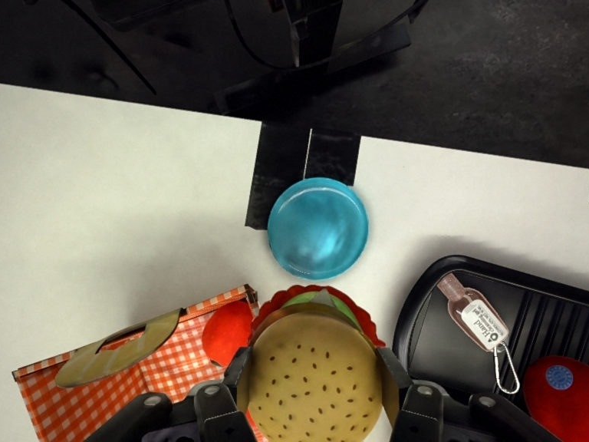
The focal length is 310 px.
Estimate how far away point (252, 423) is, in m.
0.263
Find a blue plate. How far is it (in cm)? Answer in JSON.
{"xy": [327, 240], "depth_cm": 31.6}
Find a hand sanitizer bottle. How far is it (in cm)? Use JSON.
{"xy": [465, 305], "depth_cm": 29.9}
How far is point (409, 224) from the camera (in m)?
0.319
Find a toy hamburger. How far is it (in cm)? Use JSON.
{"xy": [341, 397], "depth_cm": 13.3}
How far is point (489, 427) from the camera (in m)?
0.096
